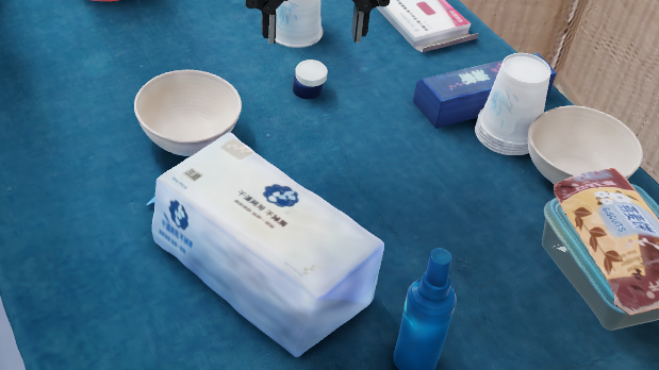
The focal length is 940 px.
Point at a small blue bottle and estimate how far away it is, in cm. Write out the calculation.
Position in the image: (425, 323)
Edges: (401, 319), (448, 331)
Span in the image = √((448 − 401)² + (331 − 319)²) = 49 px
Real span ≈ 4.1 cm
Distance from the camera = focal length × real span / span in the image = 940 × 4.1 / 49 = 78.7 cm
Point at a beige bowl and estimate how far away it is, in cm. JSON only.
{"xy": [184, 115], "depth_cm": 109.1}
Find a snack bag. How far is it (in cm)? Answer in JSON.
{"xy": [611, 245], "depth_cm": 87.3}
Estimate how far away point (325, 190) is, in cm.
102.4
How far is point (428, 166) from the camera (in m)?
1.057
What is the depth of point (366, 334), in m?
0.888
